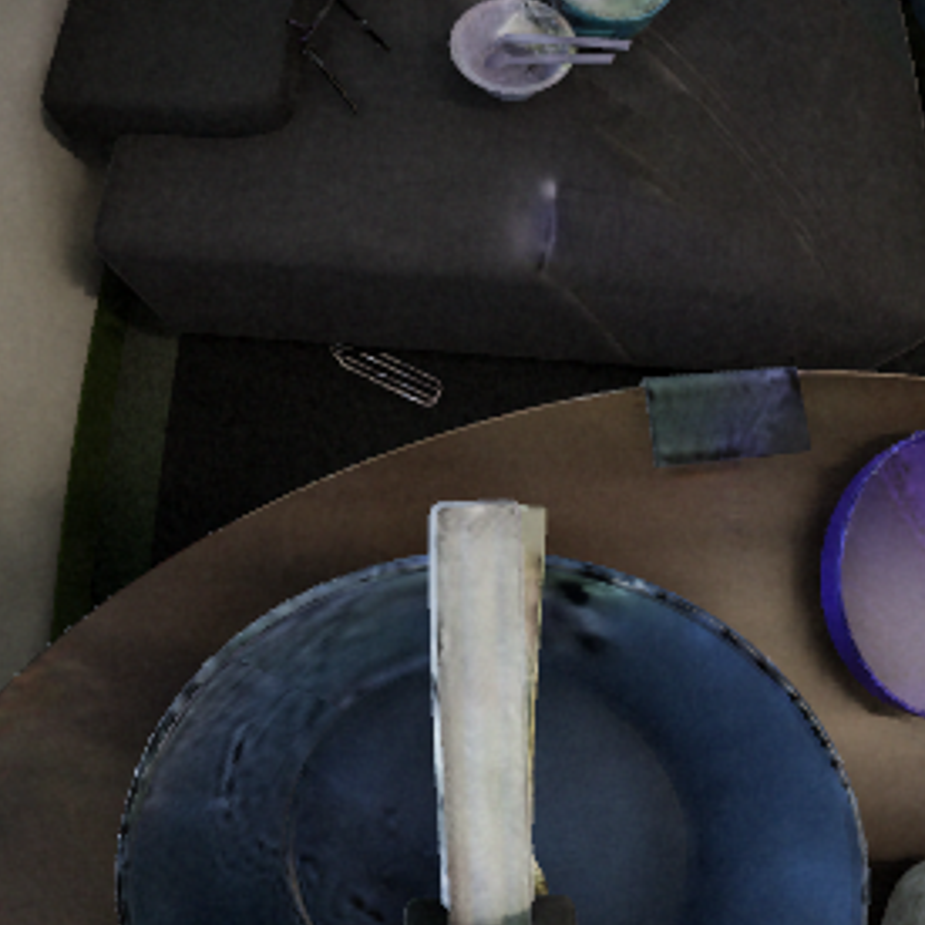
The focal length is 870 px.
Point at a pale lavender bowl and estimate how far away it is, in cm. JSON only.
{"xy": [465, 55], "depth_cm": 101.6}
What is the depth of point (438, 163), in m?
1.025
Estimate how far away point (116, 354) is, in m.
1.349
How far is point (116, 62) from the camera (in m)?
0.981
